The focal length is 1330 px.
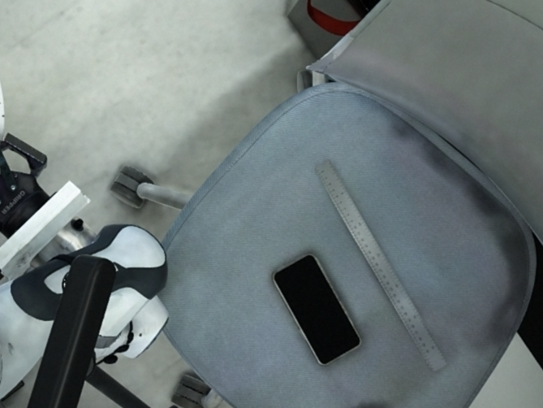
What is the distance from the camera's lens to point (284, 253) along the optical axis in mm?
1874

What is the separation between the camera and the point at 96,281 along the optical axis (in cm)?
104.7

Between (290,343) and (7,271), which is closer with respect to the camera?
(7,271)

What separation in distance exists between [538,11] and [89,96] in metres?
0.995

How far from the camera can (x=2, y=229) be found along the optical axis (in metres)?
1.656

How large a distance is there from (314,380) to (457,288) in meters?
0.244

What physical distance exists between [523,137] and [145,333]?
21.29 inches

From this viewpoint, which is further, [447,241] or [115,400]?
[447,241]

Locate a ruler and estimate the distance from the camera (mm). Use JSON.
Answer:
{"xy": [424, 336], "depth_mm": 1894}

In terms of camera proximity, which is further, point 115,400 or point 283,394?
point 283,394

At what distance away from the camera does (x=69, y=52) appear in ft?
7.559

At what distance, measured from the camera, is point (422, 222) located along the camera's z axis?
6.269 feet

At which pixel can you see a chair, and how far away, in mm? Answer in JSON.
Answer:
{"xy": [533, 94], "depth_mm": 1638}

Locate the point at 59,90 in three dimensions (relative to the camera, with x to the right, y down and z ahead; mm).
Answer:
(-366, -196, 2296)

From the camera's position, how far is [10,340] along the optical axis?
134.0 centimetres

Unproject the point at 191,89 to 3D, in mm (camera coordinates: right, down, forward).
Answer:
(-140, -200, 2333)

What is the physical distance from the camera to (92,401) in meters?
2.259

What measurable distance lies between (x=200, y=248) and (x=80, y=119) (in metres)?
0.540

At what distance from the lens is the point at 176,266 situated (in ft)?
6.066

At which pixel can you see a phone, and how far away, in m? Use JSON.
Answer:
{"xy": [300, 297], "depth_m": 1.861}
